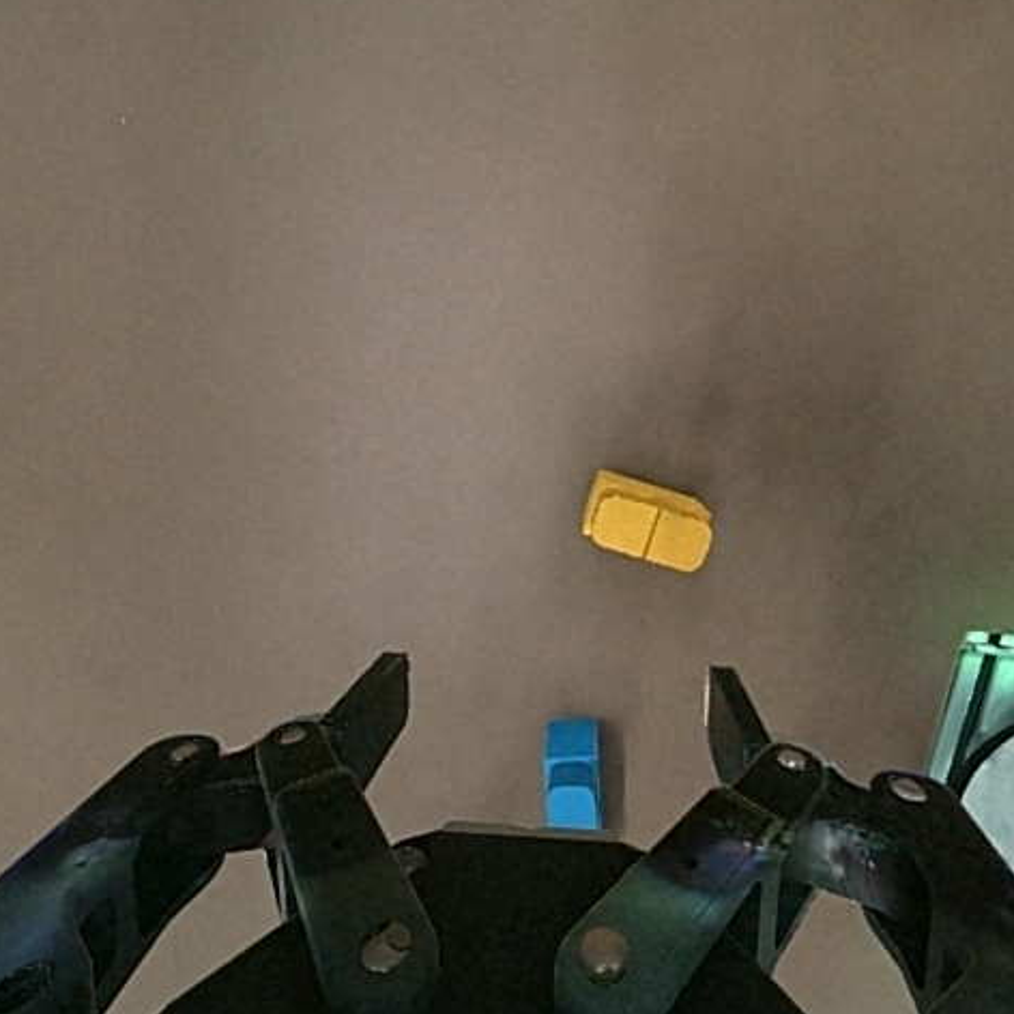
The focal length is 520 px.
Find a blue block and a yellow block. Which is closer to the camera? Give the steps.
Blue block: pixel (574, 748), depth ~ 31.3 cm
Yellow block: pixel (611, 499), depth ~ 25.5 cm
Depths: 25.5 < 31.3
Answer: yellow block
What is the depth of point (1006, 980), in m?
0.06
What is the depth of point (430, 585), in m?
0.33
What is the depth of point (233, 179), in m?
0.29
